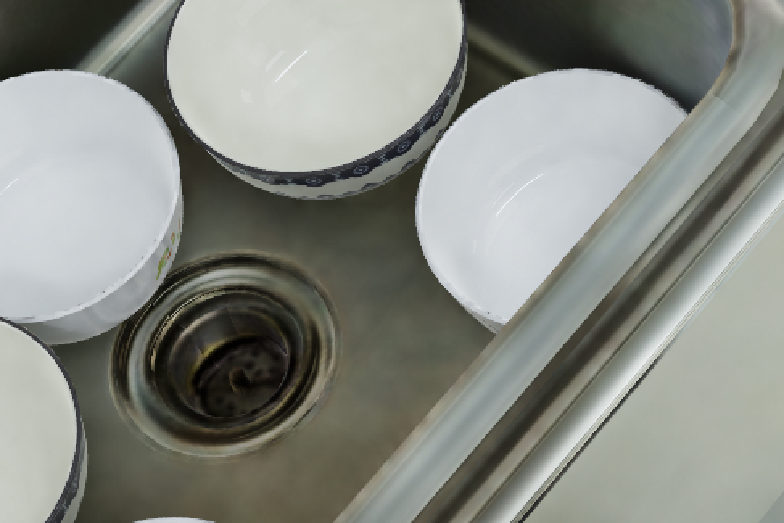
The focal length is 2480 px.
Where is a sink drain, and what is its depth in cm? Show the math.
Position in the image: (239, 356)
Opposite edges: (159, 395), (296, 326)
Size in the image = sqrt((296 - 159)**2 + (395 - 326)**2) = 153 px
Real size ~ 7.6 cm
Depth = focal length * real size / size in the image = 2480 * 7.6 / 153 = 123.2 cm
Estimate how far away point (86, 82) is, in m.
1.25
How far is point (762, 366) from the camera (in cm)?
95.8
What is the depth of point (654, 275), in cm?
98.8
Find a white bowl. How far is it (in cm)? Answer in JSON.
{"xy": [29, 200], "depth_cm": 128.4}
